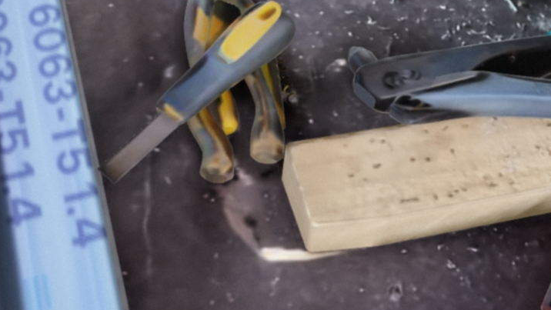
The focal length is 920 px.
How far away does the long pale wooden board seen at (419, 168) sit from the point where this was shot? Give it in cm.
55.0 cm
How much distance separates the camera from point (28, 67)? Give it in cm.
55.3 cm
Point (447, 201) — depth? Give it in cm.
54.0 cm
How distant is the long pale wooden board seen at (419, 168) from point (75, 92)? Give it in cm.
20.8 cm
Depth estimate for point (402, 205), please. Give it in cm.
53.7 cm
